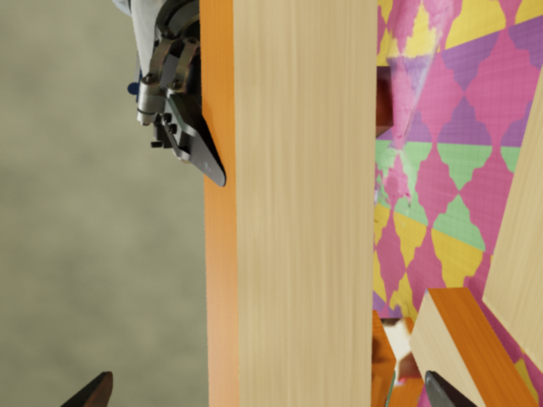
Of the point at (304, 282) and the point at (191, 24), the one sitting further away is the point at (191, 24).
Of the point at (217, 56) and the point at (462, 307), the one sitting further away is the point at (462, 307).
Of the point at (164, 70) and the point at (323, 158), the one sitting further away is the point at (164, 70).
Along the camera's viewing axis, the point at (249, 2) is 20.2cm out.
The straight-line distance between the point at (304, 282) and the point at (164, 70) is 14.7cm.
